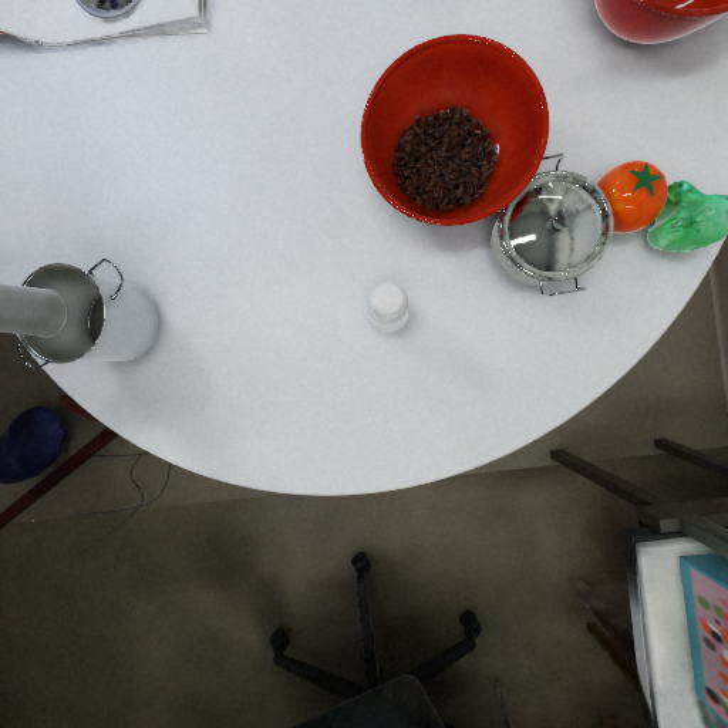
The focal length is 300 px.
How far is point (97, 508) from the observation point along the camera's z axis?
3.796 feet

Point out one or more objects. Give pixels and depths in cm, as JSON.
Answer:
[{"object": "beans", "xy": [472, 144], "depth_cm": 29.9}, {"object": "red bowl", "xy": [452, 76], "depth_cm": 27.9}, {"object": "office chair", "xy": [398, 698], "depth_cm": 62.2}, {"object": "silver low pot", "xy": [514, 270], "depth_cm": 28.7}]

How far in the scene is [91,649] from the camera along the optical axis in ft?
3.84

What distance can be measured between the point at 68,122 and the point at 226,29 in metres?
0.21

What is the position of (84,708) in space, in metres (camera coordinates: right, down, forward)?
(-1.114, 1.375, 1.179)

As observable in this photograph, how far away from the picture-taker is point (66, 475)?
1.14 m

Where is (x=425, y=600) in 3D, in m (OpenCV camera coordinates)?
(0.221, 0.848, 1.059)

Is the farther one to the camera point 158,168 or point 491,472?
point 491,472

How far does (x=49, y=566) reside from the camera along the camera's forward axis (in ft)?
3.87

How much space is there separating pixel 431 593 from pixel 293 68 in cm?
139.6

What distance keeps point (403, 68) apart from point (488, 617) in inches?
57.18

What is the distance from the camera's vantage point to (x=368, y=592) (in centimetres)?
107.6

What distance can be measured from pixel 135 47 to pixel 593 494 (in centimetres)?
147.6

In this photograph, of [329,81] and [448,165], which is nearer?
[448,165]

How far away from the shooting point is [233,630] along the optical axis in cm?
112.1

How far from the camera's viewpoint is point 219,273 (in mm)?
336

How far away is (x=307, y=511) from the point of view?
1.09 m

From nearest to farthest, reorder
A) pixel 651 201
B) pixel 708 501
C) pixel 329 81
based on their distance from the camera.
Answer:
pixel 651 201 < pixel 329 81 < pixel 708 501
